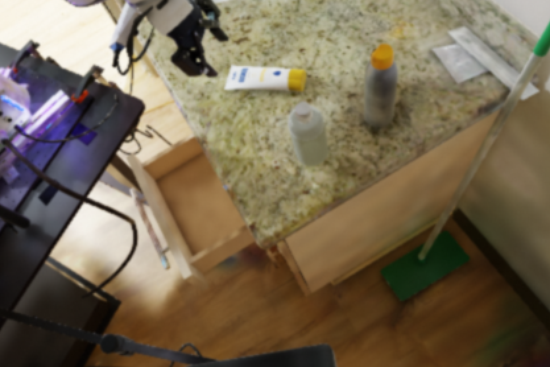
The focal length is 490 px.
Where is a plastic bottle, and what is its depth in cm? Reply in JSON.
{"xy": [315, 148], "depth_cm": 81.7}
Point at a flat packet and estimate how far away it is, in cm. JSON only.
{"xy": [458, 64], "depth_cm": 89.3}
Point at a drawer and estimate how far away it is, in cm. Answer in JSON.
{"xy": [198, 201], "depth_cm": 106.2}
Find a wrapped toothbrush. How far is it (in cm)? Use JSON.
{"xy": [488, 58], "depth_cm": 87.9}
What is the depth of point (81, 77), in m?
1.285
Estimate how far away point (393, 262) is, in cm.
153.4
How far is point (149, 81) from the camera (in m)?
2.152
